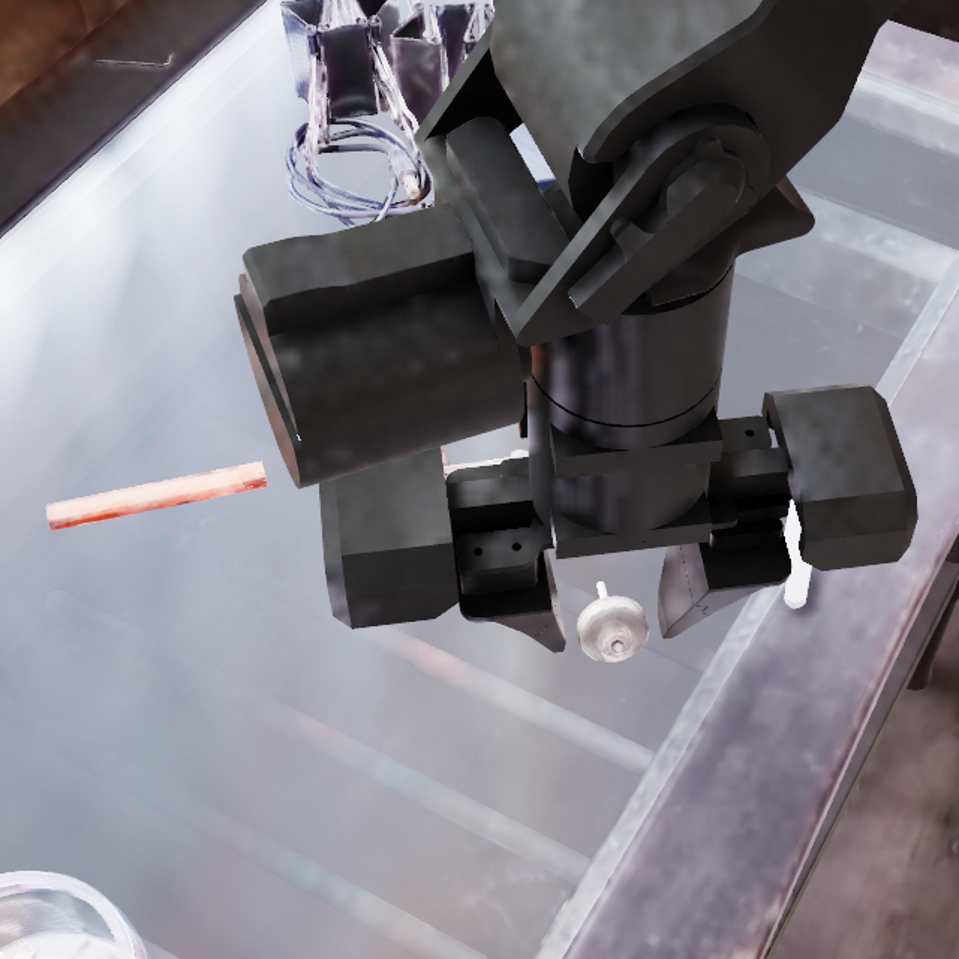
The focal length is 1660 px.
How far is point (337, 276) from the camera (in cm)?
40.0
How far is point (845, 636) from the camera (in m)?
0.621
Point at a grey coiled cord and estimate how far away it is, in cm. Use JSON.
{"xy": [400, 159], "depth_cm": 73.2}
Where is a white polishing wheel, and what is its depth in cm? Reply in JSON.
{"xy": [601, 621], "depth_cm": 59.5}
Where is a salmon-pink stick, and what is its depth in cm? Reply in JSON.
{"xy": [252, 481], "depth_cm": 64.1}
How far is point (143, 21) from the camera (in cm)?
81.1
